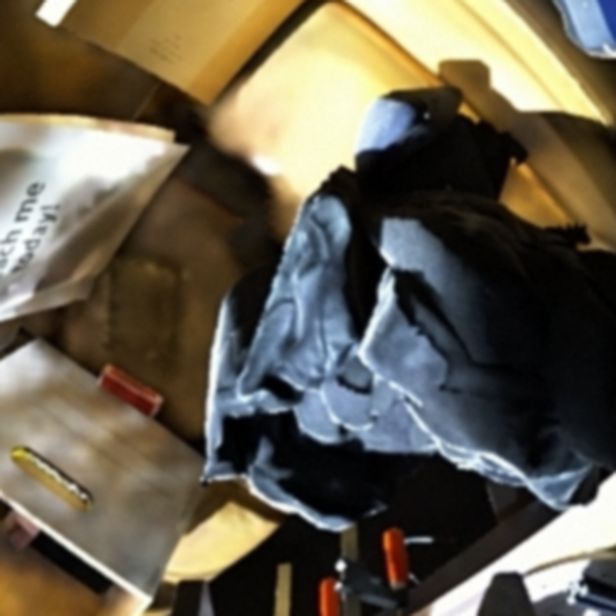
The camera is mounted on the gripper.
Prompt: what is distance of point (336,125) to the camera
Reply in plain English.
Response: Seen from the camera, point (336,125) lies at a depth of 47.9 cm.

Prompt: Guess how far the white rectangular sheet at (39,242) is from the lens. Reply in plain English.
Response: The distance between the lens and the white rectangular sheet at (39,242) is 41.2 cm.

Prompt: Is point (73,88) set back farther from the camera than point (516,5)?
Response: Yes.

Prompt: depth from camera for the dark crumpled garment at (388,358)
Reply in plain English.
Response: The camera is separated from the dark crumpled garment at (388,358) by 22.7 cm.

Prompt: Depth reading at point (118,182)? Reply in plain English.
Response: Looking through the camera, point (118,182) is about 44.4 cm away.

